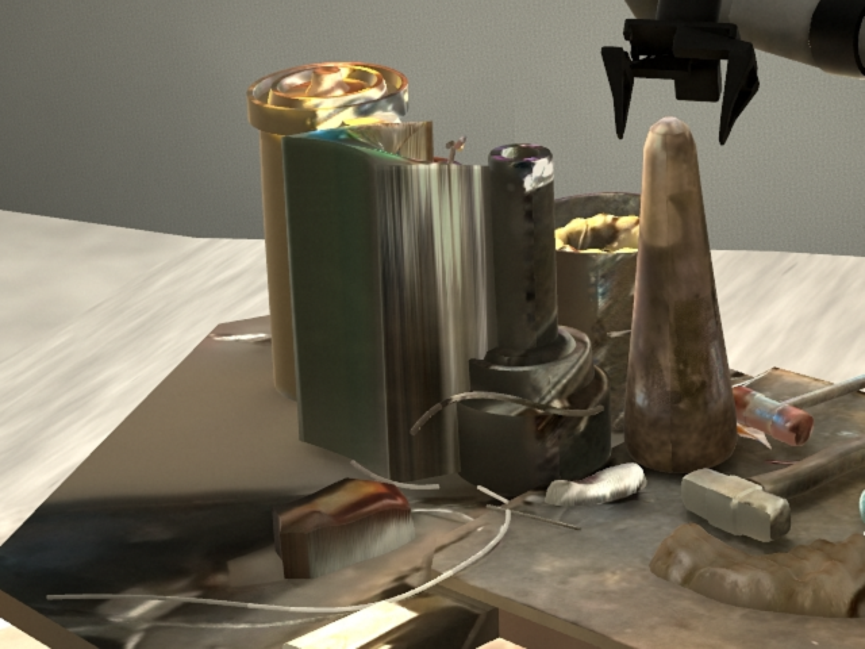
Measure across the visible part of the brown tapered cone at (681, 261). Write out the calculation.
Real size ≈ 32.7 cm
Edges: (681, 121), (681, 472)
Apparent size = 472 − 121 = 351 px
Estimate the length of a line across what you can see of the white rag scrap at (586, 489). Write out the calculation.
Real size ≈ 9.6 cm
Edges: (544, 500), (644, 475)
Apparent size = √((644 − 544)² + (500 − 475)²) = 103 px
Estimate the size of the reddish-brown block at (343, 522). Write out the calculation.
Real size ≈ 12.7 cm
Edges: (274, 548), (408, 500)
Apparent size = √((408 − 274)² + (548 − 500)²) = 142 px
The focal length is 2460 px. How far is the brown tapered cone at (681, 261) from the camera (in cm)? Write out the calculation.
Depth = focal length × real size ÷ apparent size = 2460 × 32.7 ÷ 351 = 229.2 cm
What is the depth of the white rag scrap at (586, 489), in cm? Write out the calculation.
Depth = focal length × real size ÷ apparent size = 2460 × 9.6 ÷ 103 = 229.3 cm
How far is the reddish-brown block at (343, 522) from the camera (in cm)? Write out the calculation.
Depth = focal length × real size ÷ apparent size = 2460 × 12.7 ÷ 142 = 220.0 cm
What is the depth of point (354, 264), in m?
2.25
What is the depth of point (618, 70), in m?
2.20
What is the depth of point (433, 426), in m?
2.28
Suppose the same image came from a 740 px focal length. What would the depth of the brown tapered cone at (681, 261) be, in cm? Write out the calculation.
Depth = focal length × real size ÷ apparent size = 740 × 32.7 ÷ 351 = 68.9 cm
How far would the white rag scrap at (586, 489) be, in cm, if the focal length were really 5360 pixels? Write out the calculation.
Depth = focal length × real size ÷ apparent size = 5360 × 9.6 ÷ 103 = 499.6 cm
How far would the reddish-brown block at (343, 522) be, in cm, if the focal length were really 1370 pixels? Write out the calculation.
Depth = focal length × real size ÷ apparent size = 1370 × 12.7 ÷ 142 = 122.5 cm
